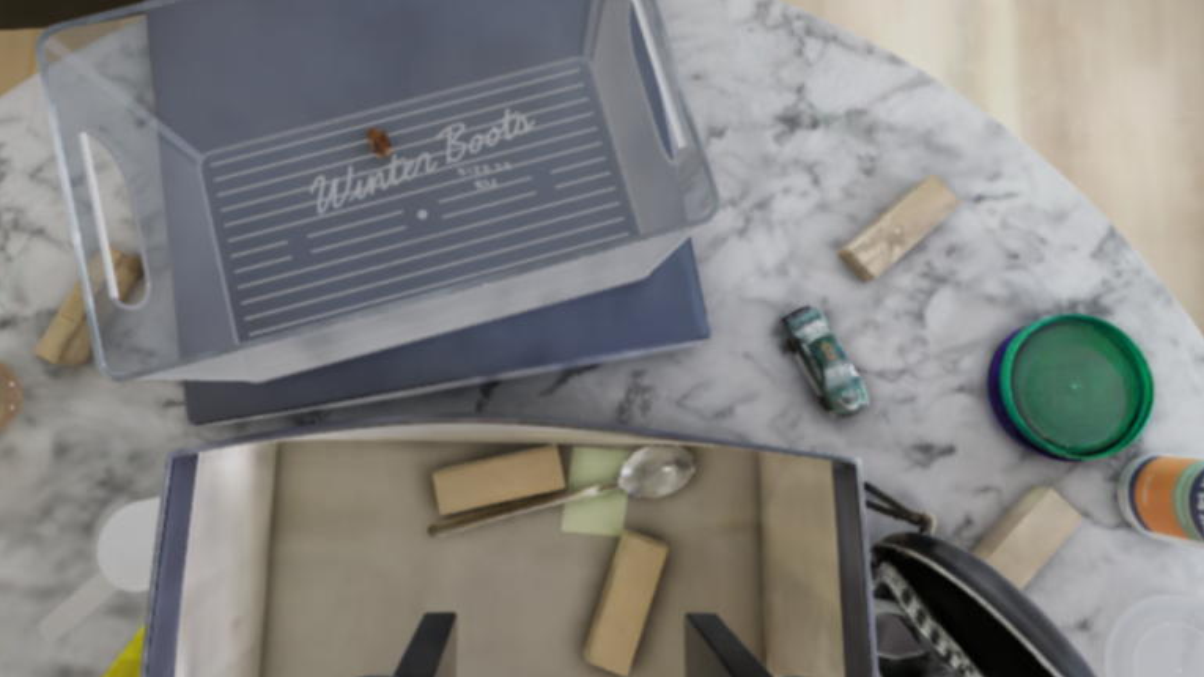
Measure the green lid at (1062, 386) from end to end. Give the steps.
Real size ≈ 9.2 cm
Endpoints: (999, 386), (1153, 386)
Size in the image = 1153 − 999 = 154 px
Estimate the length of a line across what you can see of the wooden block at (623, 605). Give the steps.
Real size ≈ 7.6 cm
Endpoints: (604, 667), (646, 536)
Size in the image = √((646 − 604)² + (667 − 536)²) = 138 px
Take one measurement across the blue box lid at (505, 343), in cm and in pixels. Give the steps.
Real size ≈ 29.2 cm
Endpoints: (225, 423), (701, 288)
Size in the image = √((701 − 225)² + (423 − 288)²) = 495 px
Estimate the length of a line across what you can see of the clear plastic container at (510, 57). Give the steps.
Real size ≈ 26.3 cm
Endpoints: (69, 225), (679, 73)
Size in the image = √((679 − 69)² + (225 − 73)²) = 629 px
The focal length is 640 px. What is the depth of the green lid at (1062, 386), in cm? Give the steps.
Distance from the camera = focal length × real size ÷ size in the image = 640 × 9.2 ÷ 154 = 38.2 cm
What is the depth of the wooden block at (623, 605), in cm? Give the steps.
Distance from the camera = focal length × real size ÷ size in the image = 640 × 7.6 ÷ 138 = 35.2 cm
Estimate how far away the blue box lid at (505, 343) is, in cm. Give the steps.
Distance from the camera = focal length × real size ÷ size in the image = 640 × 29.2 ÷ 495 = 37.8 cm
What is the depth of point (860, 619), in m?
0.276
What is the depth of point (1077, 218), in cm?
41.3
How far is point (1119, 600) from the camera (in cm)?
38.4
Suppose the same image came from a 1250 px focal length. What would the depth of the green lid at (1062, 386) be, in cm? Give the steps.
Distance from the camera = focal length × real size ÷ size in the image = 1250 × 9.2 ÷ 154 = 74.7 cm
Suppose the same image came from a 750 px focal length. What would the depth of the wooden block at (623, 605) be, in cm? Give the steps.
Distance from the camera = focal length × real size ÷ size in the image = 750 × 7.6 ÷ 138 = 41.3 cm
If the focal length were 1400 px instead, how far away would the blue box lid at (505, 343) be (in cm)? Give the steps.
Distance from the camera = focal length × real size ÷ size in the image = 1400 × 29.2 ÷ 495 = 82.6 cm
